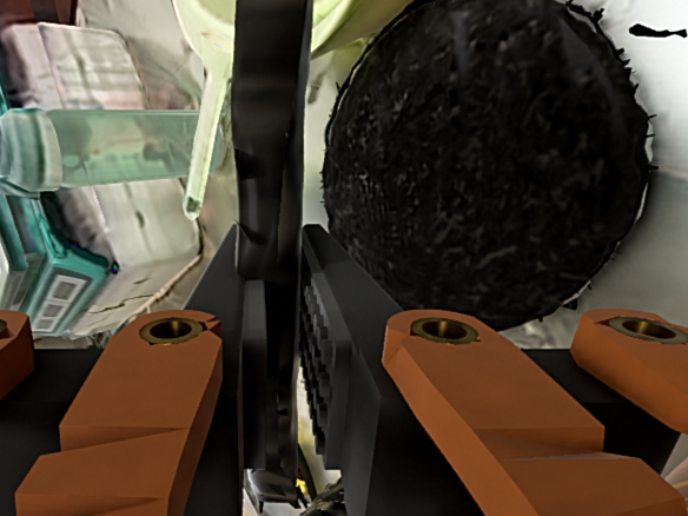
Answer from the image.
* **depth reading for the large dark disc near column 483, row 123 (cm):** 30.1
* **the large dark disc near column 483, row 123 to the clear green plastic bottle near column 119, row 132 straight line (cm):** 30.7
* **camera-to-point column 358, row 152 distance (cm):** 36.0
